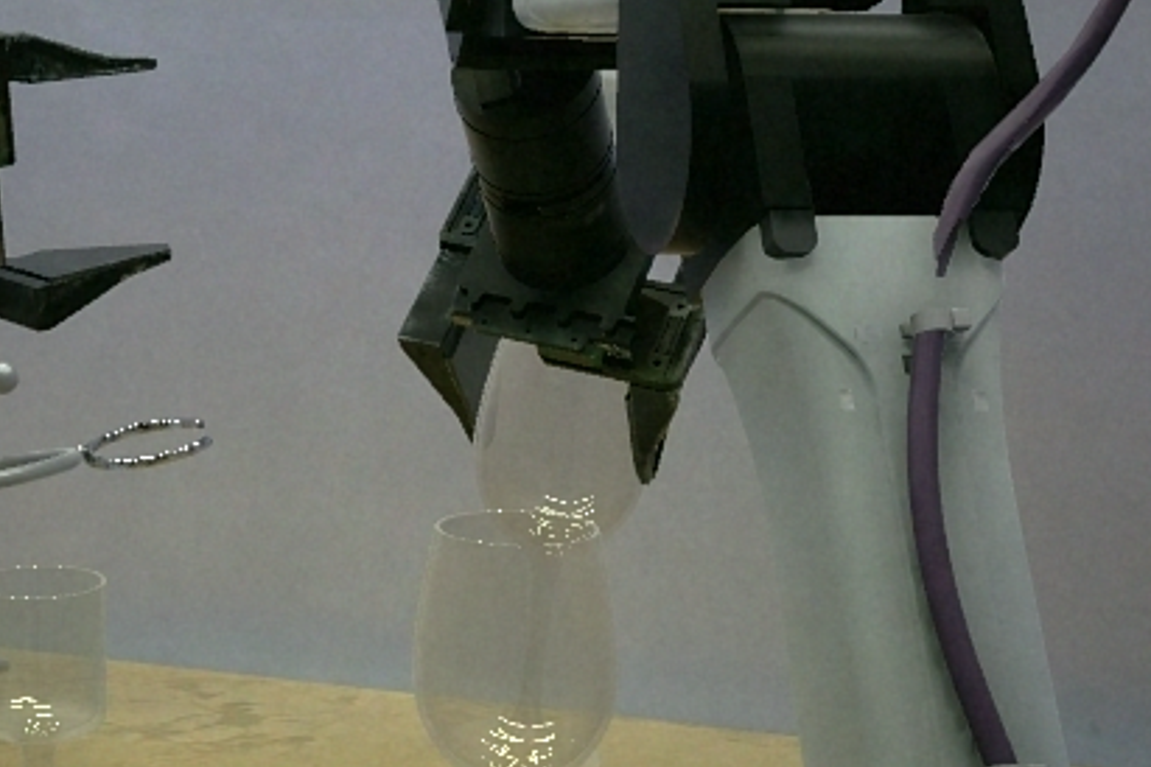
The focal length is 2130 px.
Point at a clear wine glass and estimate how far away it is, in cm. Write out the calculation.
Pixel: (483, 642)
Edge pixels: (411, 652), (618, 652)
Apparent span = 618 - 411 = 207 px
True span: about 7.6 cm
Depth = focal length * true span / apparent span = 2130 * 7.6 / 207 = 78.2 cm
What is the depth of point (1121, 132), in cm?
114.0
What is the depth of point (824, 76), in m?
0.521
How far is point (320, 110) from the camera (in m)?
1.297
